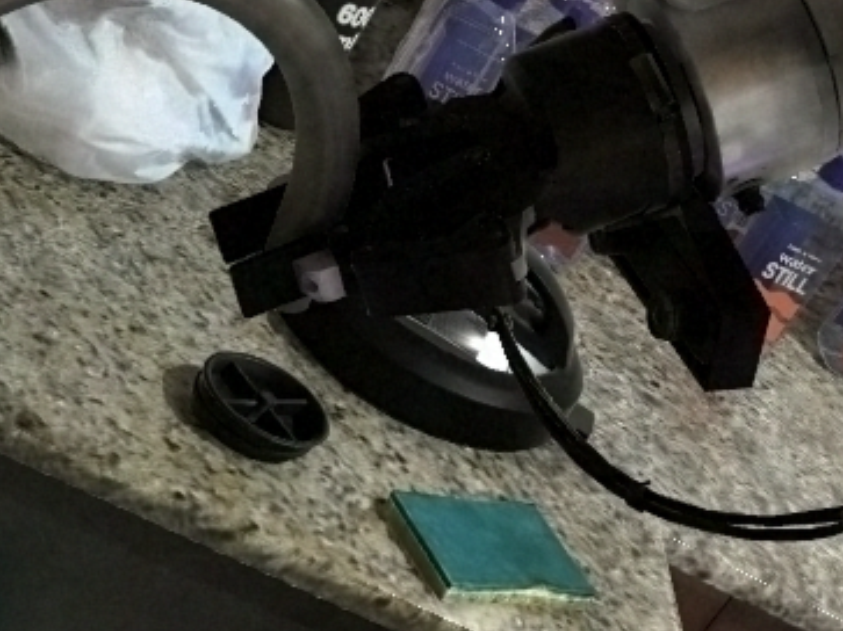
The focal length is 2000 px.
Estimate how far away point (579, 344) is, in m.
1.47
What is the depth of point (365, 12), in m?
1.49
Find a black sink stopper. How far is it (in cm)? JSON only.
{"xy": [265, 430], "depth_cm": 113.8}
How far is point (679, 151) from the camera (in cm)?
73.4
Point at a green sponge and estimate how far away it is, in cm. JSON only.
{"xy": [491, 555], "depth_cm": 113.6}
